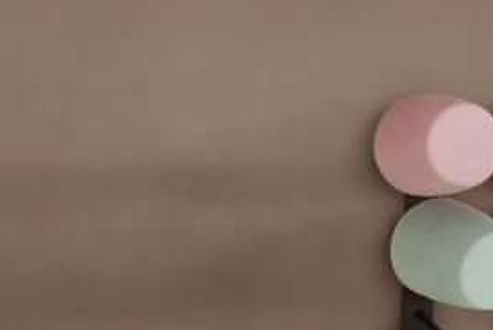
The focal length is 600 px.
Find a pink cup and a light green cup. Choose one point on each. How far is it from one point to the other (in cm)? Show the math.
Pink cup: at (461, 150), depth: about 36.5 cm
Light green cup: at (439, 268), depth: about 37.9 cm
Gap in the image plane: about 8.3 cm
Depth gap = 37.9 - 36.5 = 1.4 cm
Distance = sqrt(gap in the image plane^2 + depth gap^2) = sqrt(8.3^2 + 1.4^2) = 8.4 cm
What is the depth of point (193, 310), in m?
0.47
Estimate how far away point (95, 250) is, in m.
0.47
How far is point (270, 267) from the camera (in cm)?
47.4
